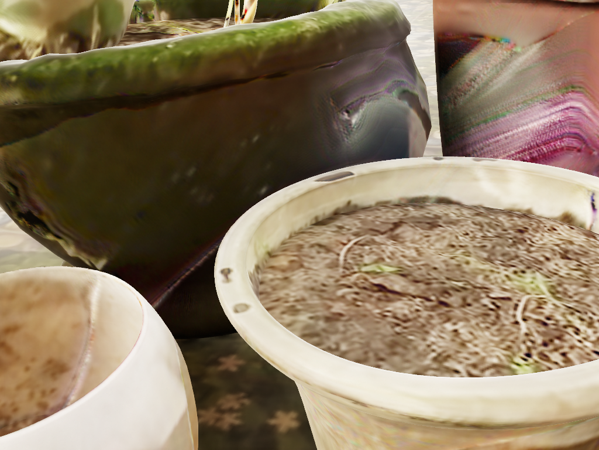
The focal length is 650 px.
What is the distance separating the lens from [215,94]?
42.9 cm

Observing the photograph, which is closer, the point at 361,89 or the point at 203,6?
the point at 361,89

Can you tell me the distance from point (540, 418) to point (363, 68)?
0.961ft

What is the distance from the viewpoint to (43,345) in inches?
18.81

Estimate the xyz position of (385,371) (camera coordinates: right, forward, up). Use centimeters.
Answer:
(3.7, 27.6, -6.3)

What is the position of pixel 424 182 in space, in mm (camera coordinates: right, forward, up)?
(93, 483, 32)

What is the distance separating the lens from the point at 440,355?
0.31 metres

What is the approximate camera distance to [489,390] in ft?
0.84

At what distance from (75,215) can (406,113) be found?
27.4 centimetres

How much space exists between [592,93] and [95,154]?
1.217ft

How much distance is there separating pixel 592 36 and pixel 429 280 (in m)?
0.23

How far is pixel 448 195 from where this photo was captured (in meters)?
0.48

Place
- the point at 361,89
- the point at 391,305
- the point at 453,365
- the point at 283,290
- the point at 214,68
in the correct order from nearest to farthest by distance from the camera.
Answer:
the point at 453,365, the point at 391,305, the point at 283,290, the point at 214,68, the point at 361,89

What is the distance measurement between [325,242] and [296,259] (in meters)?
0.03

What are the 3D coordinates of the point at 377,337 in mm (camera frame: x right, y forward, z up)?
(40, 331, -57)

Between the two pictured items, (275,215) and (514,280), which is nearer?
(514,280)

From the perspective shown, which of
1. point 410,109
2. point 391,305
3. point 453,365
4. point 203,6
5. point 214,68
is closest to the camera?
point 453,365

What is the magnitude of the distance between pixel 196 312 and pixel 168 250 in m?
0.07

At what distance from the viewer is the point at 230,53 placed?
40.5 cm

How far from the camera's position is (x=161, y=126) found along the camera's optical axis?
1.452 feet

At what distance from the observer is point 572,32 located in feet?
1.54

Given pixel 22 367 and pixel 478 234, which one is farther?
pixel 22 367

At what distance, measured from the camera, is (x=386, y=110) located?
0.49 m
